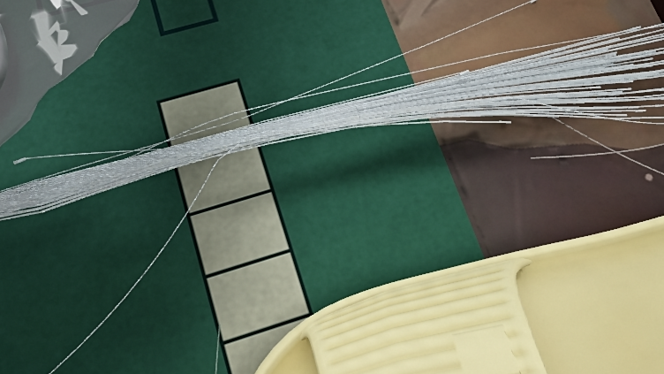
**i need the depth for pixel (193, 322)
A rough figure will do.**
Maybe 11 in.

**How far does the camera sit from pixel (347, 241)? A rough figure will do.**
Around 11 in.

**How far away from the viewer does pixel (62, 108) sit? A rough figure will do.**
Depth: 12 in.

